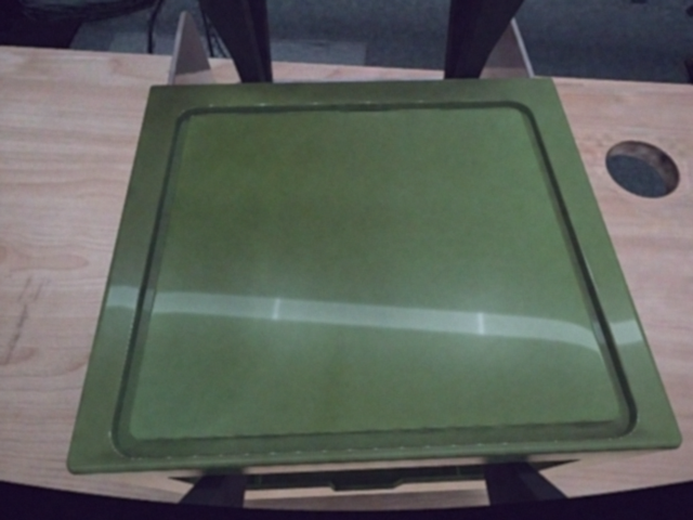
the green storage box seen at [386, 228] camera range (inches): 5.1
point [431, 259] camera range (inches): 4.9
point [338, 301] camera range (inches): 4.7
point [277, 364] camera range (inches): 4.4
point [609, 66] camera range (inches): 49.1
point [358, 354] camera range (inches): 4.4
